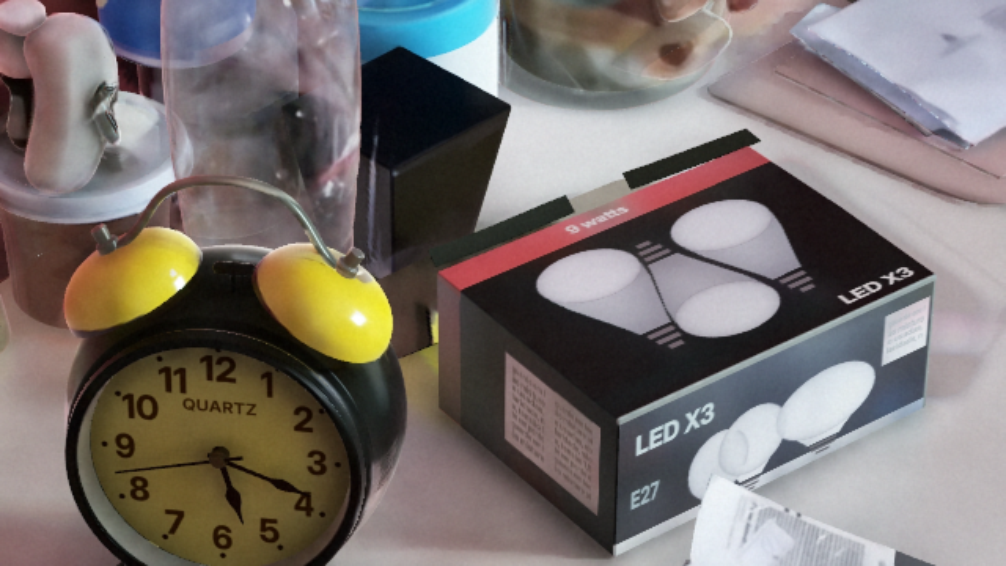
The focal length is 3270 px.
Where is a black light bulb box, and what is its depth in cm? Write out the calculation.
Position in the image: (728, 315)
Endpoints: (465, 430), (875, 232)
Apparent size = sqrt((875 - 465)**2 + (430 - 232)**2) = 455 px
True size ~ 17.1 cm
Depth = focal length * true size / apparent size = 3270 * 17.1 / 455 = 122.9 cm
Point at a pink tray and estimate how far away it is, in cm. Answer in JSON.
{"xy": [797, 76], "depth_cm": 143.7}
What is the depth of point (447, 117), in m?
1.289
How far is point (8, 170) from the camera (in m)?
1.261
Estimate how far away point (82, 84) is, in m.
1.248
